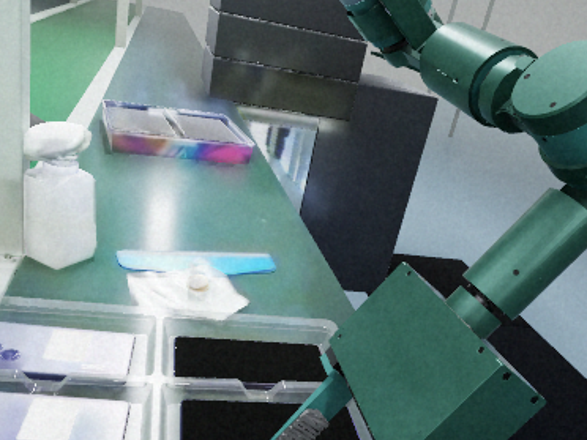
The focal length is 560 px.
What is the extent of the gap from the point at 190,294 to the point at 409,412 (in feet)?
1.449

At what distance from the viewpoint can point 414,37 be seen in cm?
52.2

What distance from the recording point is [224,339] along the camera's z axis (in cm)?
61.5

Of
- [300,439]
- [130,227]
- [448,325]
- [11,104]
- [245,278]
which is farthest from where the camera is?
[130,227]

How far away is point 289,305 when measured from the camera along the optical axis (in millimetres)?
742

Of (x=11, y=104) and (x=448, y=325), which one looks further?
(x=11, y=104)

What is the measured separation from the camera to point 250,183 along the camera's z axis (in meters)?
1.207

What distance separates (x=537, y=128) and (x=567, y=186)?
71 mm

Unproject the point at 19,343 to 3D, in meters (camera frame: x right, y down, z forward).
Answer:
(-0.266, 0.120, 0.542)

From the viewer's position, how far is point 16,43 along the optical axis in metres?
0.629

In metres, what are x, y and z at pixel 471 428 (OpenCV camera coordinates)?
(0.099, 0.116, 0.303)

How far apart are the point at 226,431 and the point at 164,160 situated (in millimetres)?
856

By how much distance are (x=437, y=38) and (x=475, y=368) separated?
0.932 ft

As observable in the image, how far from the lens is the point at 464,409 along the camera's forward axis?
0.298 meters

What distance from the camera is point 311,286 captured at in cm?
80.8

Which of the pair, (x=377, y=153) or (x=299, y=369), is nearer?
(x=299, y=369)

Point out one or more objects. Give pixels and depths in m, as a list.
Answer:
- blue strip (264, 264): 0.838 m
- multicoloured box (199, 149): 1.284 m
- white bottle (59, 243): 0.698 m

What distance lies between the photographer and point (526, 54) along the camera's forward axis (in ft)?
1.365
